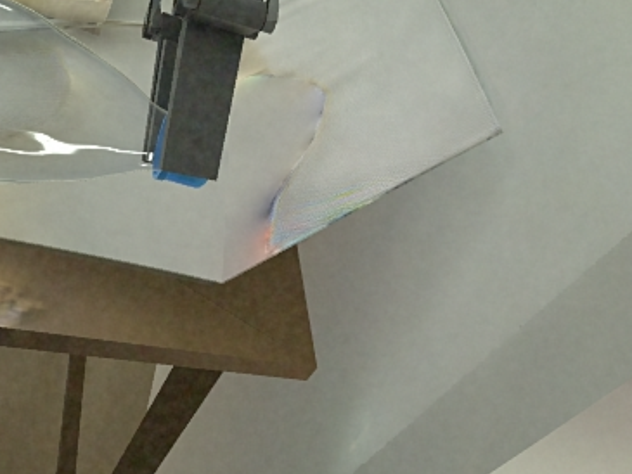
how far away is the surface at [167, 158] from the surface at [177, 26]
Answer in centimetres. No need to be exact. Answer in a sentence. A string stretched from the surface at [177, 26] to the surface at [167, 158] would measure 8 centimetres.
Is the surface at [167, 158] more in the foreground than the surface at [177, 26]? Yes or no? Yes
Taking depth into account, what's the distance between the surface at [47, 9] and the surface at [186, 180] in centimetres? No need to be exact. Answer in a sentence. The surface at [47, 9] and the surface at [186, 180] are 30 centimetres apart.
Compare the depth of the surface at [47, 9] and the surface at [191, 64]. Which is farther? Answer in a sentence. Between the surface at [47, 9] and the surface at [191, 64], the greater distance from the camera belongs to the surface at [47, 9].
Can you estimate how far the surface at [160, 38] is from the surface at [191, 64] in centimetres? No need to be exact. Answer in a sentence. The surface at [160, 38] lies at a distance from the surface at [191, 64] of about 6 centimetres.
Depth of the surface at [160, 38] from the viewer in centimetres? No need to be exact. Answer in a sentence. In camera coordinates, the surface at [160, 38] has a depth of 29 centimetres.
